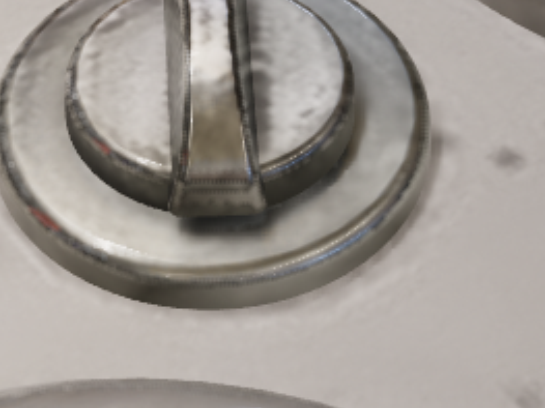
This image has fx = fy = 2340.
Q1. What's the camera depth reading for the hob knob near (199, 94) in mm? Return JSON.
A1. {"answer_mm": 262}

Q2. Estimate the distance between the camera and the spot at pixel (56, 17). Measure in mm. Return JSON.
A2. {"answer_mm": 288}

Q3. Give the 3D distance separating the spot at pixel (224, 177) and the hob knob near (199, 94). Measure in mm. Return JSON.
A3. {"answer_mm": 10}

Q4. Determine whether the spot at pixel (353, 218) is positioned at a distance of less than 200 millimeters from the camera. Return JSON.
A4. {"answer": false}

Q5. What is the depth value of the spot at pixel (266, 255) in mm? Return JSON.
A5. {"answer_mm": 264}

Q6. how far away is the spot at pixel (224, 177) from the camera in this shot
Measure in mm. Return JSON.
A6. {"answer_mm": 260}

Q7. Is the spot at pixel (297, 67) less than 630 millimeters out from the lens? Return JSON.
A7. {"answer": true}

